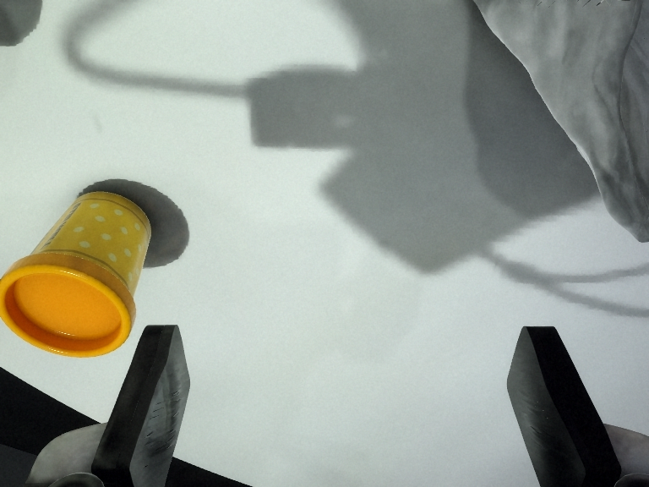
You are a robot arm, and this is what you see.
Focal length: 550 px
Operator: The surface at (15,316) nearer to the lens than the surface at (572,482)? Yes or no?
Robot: No.
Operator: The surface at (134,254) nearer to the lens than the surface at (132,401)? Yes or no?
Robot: No.
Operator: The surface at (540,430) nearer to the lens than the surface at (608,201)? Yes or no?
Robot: Yes.
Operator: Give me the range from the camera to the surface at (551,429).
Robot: Somewhere near 107mm.
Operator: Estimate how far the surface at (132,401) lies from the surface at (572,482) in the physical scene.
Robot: ~84mm
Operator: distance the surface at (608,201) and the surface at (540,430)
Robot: That's roughly 75mm.
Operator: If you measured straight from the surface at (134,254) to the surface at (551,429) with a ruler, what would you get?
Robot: About 174mm apart.
